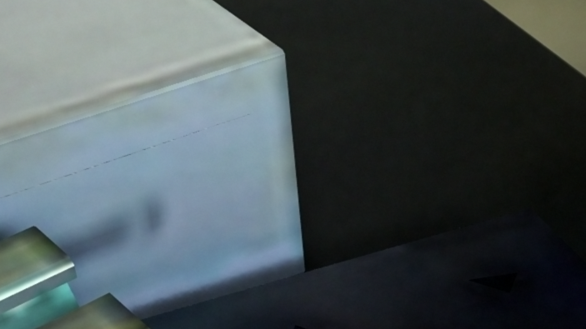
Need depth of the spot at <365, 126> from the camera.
around 8.5 inches
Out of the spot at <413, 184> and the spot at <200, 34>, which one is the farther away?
the spot at <413, 184>
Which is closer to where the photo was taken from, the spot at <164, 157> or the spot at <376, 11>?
the spot at <164, 157>
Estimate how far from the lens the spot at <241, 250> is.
around 6.7 inches
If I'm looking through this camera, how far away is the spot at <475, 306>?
around 5.9 inches
